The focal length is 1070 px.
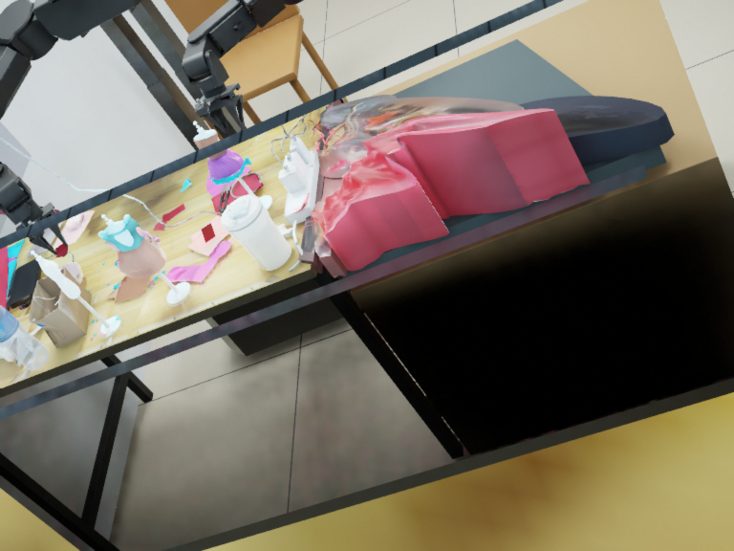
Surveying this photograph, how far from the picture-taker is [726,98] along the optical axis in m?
3.106

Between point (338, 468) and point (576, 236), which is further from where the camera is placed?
point (338, 468)

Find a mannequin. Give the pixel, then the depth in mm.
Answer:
[229, 158], 2365 mm

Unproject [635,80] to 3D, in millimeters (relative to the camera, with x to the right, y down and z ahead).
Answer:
(580, -420, 2310)

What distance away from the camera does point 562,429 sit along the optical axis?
2593 mm

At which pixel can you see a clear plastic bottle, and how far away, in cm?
(37, 355), 245.5 cm

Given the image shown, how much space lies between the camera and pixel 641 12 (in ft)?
8.094

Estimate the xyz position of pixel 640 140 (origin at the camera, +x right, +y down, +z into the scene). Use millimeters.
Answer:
(524, -259, 2046)

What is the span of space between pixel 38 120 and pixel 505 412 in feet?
6.251

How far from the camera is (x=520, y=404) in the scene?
8.324 ft

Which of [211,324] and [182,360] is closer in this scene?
[211,324]

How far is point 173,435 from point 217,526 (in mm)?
446

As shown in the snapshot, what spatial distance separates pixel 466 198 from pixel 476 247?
0.356 feet

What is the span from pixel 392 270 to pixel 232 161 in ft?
1.508

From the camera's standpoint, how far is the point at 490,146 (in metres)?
2.023

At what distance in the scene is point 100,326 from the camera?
2466mm

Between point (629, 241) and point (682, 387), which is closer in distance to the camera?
point (629, 241)

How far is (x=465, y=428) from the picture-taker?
8.534 ft

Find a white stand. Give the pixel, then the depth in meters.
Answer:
[74,291], 2.349 meters

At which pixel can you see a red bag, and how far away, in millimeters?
[467, 174], 2098 millimeters

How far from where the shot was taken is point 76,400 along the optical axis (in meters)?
3.200
